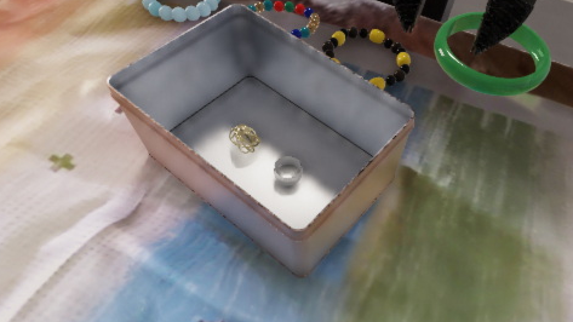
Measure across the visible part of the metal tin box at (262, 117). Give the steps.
Physical size ≈ 16.3 cm
Edge pixels: (169, 40), (370, 206)
Apparent size = √((370 − 169)² + (206 − 40)²) = 261 px
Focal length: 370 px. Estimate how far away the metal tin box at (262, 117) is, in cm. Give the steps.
Distance from the camera = focal length × physical size ÷ apparent size = 370 × 16.3 ÷ 261 = 23.1 cm
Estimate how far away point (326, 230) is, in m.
0.203
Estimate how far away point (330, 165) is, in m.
0.269
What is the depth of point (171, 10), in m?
0.334
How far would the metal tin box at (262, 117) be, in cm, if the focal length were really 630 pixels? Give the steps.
Distance from the camera = focal length × physical size ÷ apparent size = 630 × 16.3 ÷ 261 = 39.3 cm
